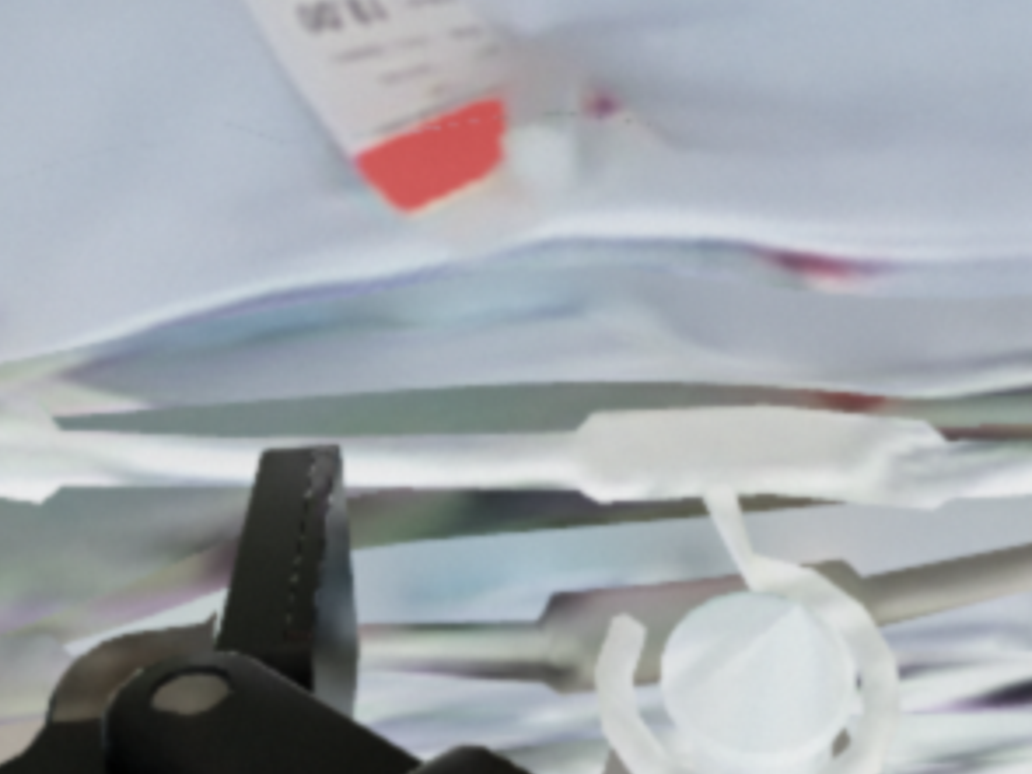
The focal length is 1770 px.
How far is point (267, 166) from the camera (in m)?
0.294
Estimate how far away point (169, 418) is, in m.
0.329
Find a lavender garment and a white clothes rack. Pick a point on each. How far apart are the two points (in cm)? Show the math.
Lavender garment: pixel (837, 138), depth ≈ 30.6 cm
White clothes rack: pixel (771, 712), depth ≈ 23.0 cm
Offset in the image plane ≈ 8.4 cm
Depth offset = 30.6 - 23.0 = 7.6 cm
Distance = sqrt(offset in the image plane^2 + depth offset^2) = sqrt(8.4^2 + 7.6^2) = 11.3 cm
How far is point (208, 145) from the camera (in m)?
0.296
